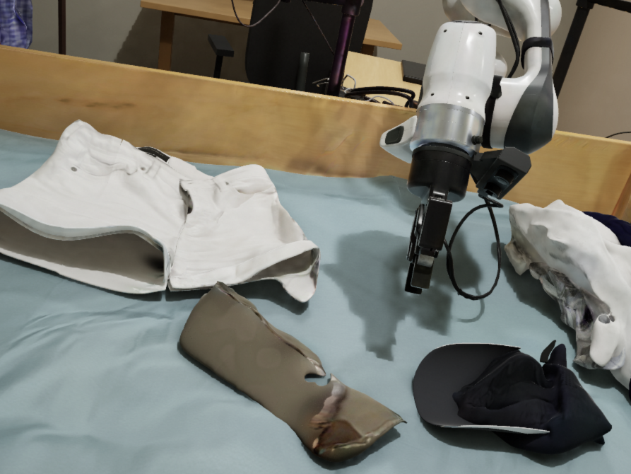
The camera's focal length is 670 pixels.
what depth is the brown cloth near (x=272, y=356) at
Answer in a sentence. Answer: From the lens, the brown cloth near (x=272, y=356) is about 31.4 in away.
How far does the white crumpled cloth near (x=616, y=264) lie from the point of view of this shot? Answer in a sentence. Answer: Looking through the camera, the white crumpled cloth near (x=616, y=264) is about 36.2 in away.
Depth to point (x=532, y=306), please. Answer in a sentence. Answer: In camera coordinates, point (x=532, y=306) has a depth of 41.0 in.
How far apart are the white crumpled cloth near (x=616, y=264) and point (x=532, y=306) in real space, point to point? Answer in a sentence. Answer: distance from the white crumpled cloth near (x=616, y=264) to point (x=532, y=306) is roughly 6.3 in
